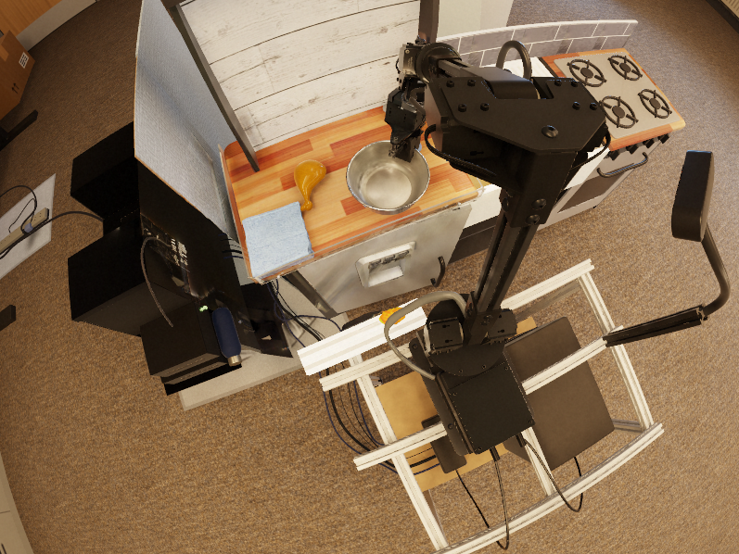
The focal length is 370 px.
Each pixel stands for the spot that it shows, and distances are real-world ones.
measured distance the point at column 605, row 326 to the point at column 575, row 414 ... 167mm
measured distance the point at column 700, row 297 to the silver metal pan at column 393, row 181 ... 1310mm
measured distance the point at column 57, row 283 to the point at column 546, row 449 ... 1766mm
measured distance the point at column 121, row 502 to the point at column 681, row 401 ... 1991mm
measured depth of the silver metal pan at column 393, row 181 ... 550mm
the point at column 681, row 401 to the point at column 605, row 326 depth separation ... 369mm
